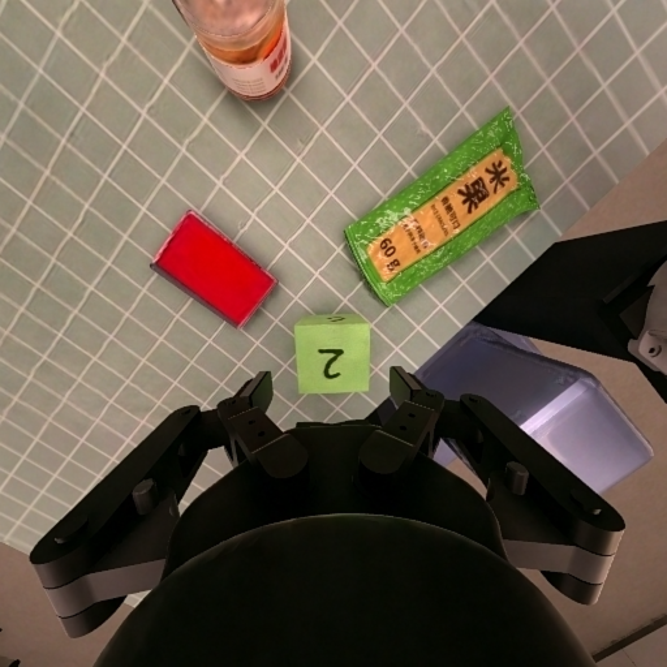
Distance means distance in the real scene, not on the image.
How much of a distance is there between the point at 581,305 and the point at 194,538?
47.1 centimetres

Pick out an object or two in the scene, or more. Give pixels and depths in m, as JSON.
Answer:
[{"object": "green numbered die", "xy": [336, 357], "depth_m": 0.196}, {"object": "clear jar", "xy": [248, 80], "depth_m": 0.182}]

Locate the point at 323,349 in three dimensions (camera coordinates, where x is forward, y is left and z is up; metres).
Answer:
(0.194, 0.009, -0.016)

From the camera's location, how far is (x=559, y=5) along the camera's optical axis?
0.20 metres

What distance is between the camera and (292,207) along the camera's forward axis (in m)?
0.23

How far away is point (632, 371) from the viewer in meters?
1.09

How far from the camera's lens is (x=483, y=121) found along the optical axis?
21.6 centimetres

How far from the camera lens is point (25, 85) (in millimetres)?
202

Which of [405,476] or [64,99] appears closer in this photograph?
[405,476]

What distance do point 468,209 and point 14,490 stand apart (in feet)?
2.39

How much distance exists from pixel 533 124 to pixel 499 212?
100 millimetres

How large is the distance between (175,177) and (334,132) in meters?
0.18

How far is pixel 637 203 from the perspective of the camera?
2.984 feet

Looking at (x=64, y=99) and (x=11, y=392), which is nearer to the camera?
(x=64, y=99)

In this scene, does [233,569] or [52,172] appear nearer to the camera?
[233,569]

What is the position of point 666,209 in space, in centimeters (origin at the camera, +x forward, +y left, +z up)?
(91.7, -150.2, 56.1)

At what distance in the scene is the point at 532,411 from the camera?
0.28m

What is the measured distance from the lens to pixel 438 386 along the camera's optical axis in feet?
1.42
